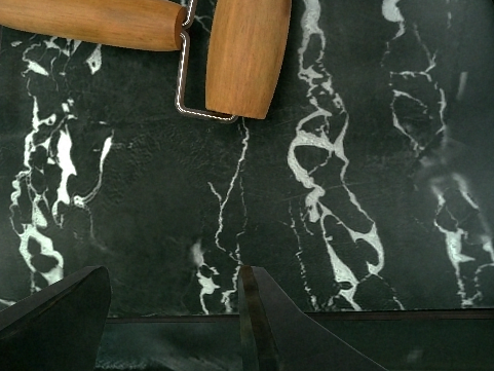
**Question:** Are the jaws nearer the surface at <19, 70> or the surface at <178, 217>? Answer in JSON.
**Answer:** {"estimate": "surface at <178, 217>"}

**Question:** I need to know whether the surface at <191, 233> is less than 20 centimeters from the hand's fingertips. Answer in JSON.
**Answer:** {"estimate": true}

